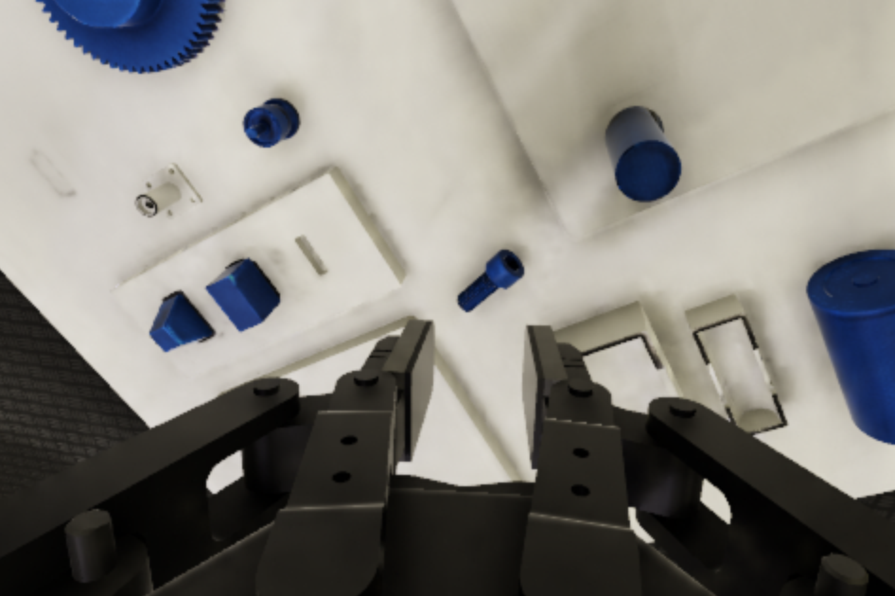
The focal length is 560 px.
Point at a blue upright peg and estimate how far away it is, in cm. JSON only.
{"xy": [649, 150], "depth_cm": 13.6}
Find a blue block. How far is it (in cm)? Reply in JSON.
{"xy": [250, 303], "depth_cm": 20.7}
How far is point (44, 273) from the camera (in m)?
0.244
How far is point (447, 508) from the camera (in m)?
0.079
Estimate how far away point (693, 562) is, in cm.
9.7
